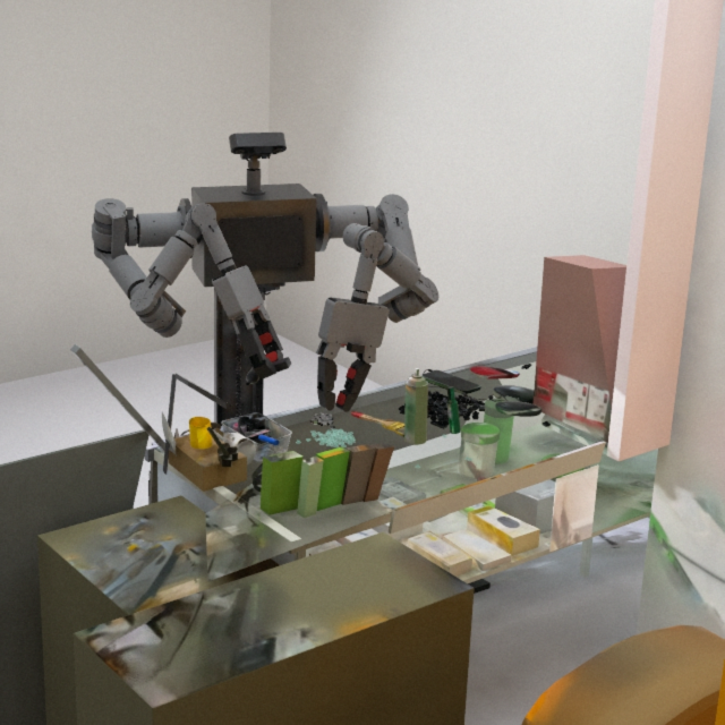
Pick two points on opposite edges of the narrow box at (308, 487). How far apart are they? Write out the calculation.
True span ~ 14.7 cm
Edge pixels: (305, 517), (313, 456)
Span in pixels = sqrt((313 - 305)**2 + (517 - 456)**2) = 62 px
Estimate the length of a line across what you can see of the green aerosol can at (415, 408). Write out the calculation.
True span ~ 20.7 cm
Edge pixels: (415, 444), (417, 368)
Span in pixels = sqrt((417 - 415)**2 + (444 - 368)**2) = 76 px
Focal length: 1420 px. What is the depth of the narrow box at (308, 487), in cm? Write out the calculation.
Distance from the camera = focal length * true span / span in pixels = 1420 * 14.7 / 62 = 336.7 cm
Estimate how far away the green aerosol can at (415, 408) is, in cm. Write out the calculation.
Distance from the camera = focal length * true span / span in pixels = 1420 * 20.7 / 76 = 386.8 cm
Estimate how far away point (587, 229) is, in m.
5.233
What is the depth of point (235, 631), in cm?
287.9
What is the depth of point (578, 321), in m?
3.809
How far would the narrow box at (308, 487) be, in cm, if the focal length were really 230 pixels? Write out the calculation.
Distance from the camera = focal length * true span / span in pixels = 230 * 14.7 / 62 = 54.5 cm
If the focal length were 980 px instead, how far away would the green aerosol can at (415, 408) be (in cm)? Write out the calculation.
Distance from the camera = focal length * true span / span in pixels = 980 * 20.7 / 76 = 266.9 cm
